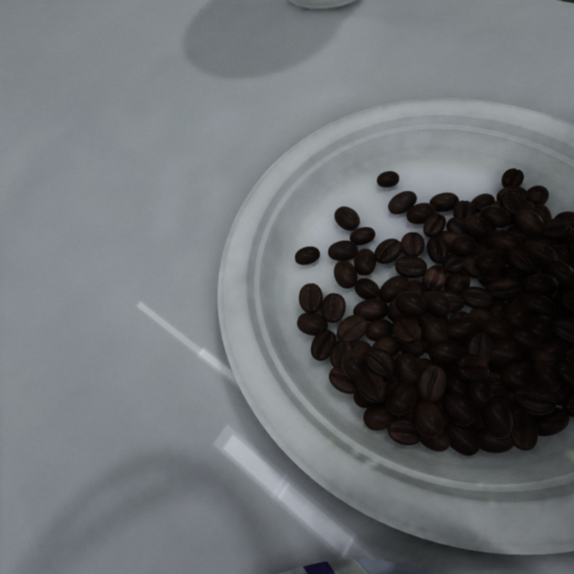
Operator: How far is the coffee bean at (x=339, y=253) from me, looking through this camera?
Robot: Roughly 0.13 m
Operator: How far is the spot at pixel (x=447, y=396) from where the picture was taken?
Robot: Roughly 0.10 m
Operator: For this image, is the camera closer to the spot at pixel (x=258, y=81) or not, when compared with the spot at pixel (x=419, y=288)? (yes/no)
Robot: No
Operator: Give me the depth of the spot at pixel (x=96, y=463).
Robot: Roughly 0.12 m
Operator: Let me know the depth of the spot at pixel (x=231, y=233).
Robot: Roughly 0.13 m
Operator: What distance is the spot at pixel (x=323, y=187) from the camera at?
Robot: Roughly 0.15 m
Operator: How far away does the spot at pixel (x=359, y=264) sit from the point where this was shot?
Robot: Roughly 0.13 m
